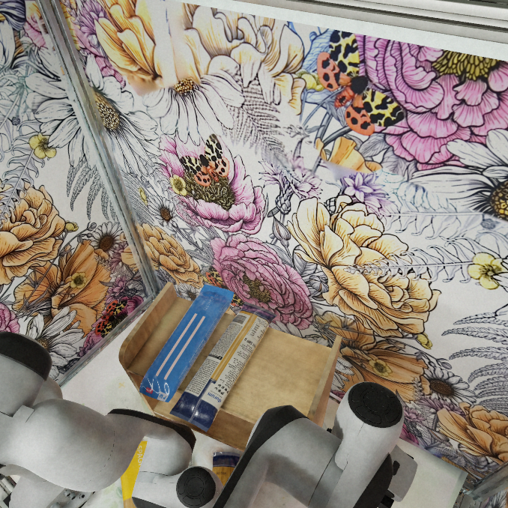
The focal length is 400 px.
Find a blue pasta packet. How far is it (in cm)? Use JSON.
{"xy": [185, 335], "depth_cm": 80.7}
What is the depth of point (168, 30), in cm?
71.5
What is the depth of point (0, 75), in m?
0.815
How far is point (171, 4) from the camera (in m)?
0.676
